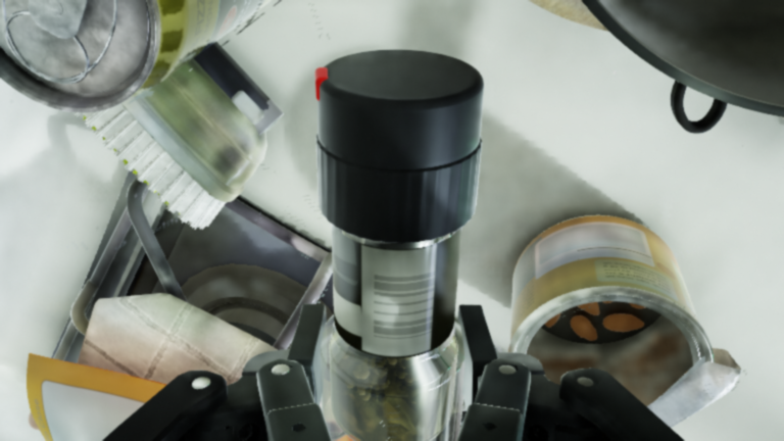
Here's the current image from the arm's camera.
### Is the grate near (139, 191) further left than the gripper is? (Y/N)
Y

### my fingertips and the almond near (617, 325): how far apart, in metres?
The fingertips are 0.174 m from the almond near (617, 325).

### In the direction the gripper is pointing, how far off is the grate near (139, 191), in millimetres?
121 mm or so.

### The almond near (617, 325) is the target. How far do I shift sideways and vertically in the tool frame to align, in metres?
In the gripper frame, pointing the fingers straight at the almond near (617, 325) calls for a shift of 0.114 m to the right and 0.061 m down.

